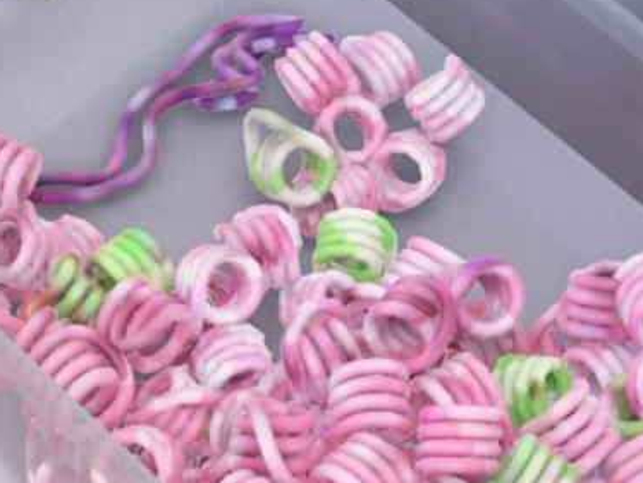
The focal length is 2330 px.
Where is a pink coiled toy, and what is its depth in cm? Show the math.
Pixel: (289, 435)
Edges: (232, 438), (311, 449)
Size in pixels = √((311 − 232)² + (449 − 438)²) = 80 px
Real size ≈ 3.2 cm
Distance = focal length × real size / size in pixels = 2330 × 3.2 / 80 = 93.2 cm
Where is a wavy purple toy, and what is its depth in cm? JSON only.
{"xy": [260, 45], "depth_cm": 118.4}
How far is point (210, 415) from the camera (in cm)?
103.9
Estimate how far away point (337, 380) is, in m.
0.975
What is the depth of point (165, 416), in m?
0.981
